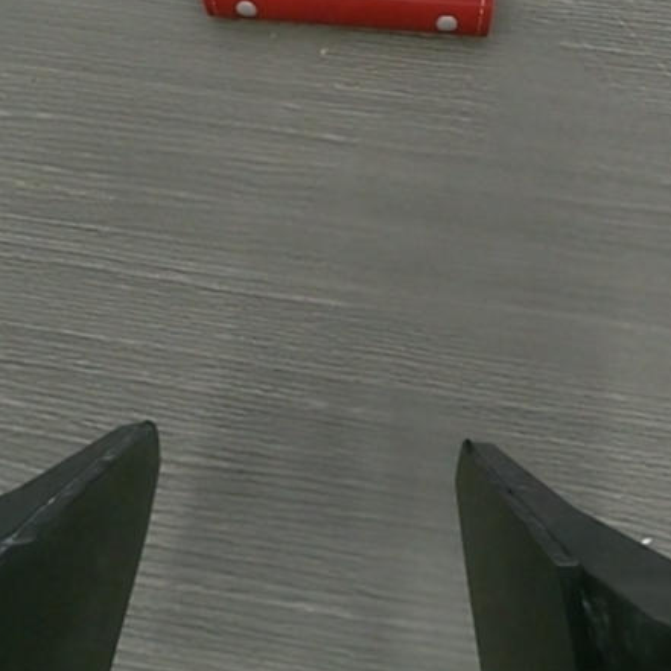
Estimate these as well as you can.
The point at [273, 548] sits 9.4 in from the camera.
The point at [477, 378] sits 9.9 in from the camera.
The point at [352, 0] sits 10.9 in from the camera.
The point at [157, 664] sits 9.1 in from the camera.
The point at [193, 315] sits 10.3 in from the camera.
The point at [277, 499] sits 9.6 in from the camera.
